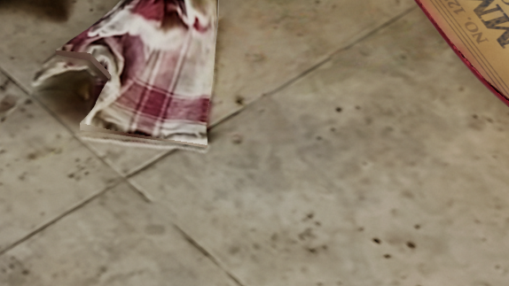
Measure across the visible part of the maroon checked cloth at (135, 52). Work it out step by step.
Actual size ≈ 18.7 cm
Endpoints: (61, 46), (214, 59)
Apparent size = sqrt((214 - 61)^2 + (59 - 46)^2) = 154 px
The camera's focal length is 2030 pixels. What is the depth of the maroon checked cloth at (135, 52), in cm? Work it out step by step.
Depth = focal length * actual size / apparent size = 2030 * 18.7 / 154 = 246.5 cm
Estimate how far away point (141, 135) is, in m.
2.362
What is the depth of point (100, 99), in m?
2.390
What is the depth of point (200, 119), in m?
2.376
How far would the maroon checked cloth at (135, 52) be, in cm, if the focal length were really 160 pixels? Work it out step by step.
Depth = focal length * actual size / apparent size = 160 * 18.7 / 154 = 19.4 cm
